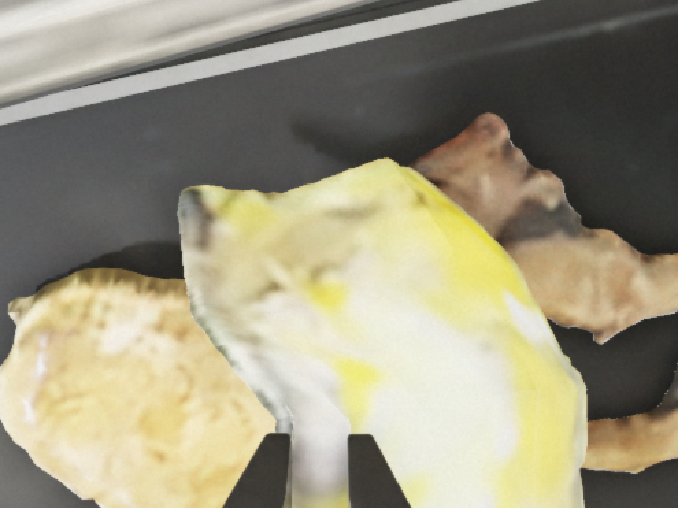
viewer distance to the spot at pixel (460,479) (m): 0.165
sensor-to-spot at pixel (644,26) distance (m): 0.239
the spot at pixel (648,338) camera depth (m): 0.252
